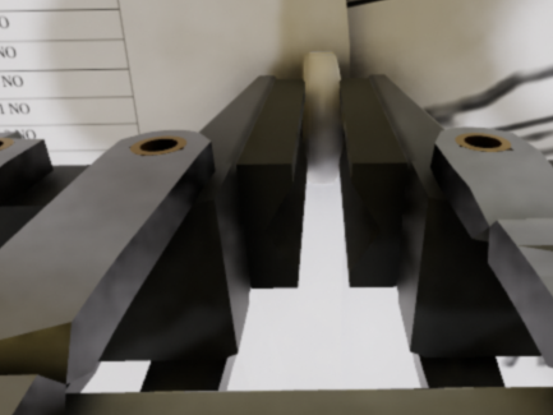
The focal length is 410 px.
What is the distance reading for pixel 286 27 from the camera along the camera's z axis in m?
0.101

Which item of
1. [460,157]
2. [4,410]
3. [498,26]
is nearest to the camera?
[4,410]

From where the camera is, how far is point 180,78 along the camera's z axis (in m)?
0.110

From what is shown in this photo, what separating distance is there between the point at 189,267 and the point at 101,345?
0.022m

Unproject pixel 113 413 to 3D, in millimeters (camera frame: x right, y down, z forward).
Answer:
(-9, 11, 24)

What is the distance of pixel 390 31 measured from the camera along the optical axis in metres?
0.103

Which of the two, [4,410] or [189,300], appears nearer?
[4,410]

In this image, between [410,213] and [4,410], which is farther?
[410,213]

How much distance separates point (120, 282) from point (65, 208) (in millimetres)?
10

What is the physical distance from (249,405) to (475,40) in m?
0.110

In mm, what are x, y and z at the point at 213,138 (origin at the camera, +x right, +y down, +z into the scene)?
(-9, -10, 63)

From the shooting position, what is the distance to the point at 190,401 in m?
0.024

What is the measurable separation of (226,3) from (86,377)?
0.086 meters

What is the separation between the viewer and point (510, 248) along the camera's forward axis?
0.090 ft

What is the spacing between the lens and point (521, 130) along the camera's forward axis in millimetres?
108

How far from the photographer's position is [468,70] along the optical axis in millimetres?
104

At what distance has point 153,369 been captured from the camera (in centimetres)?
5.7

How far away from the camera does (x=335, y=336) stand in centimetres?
13.4

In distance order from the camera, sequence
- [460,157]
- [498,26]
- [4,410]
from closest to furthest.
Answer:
[4,410] → [460,157] → [498,26]

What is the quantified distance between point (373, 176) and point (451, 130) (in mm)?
12

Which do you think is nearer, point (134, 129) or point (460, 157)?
point (460, 157)

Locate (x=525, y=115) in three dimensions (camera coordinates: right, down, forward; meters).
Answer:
(0.070, -0.026, 0.106)

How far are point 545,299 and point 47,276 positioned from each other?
31mm
